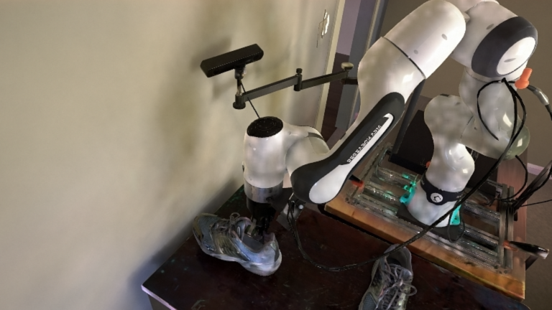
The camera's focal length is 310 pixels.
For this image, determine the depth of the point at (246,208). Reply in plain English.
Along the camera's viewing axis, the point at (246,208) is 103.3 cm out.
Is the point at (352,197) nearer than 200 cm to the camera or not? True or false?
true
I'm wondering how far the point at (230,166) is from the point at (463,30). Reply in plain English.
The direct distance between the point at (463,30) and the point at (230,166) works out to 81.0 cm.
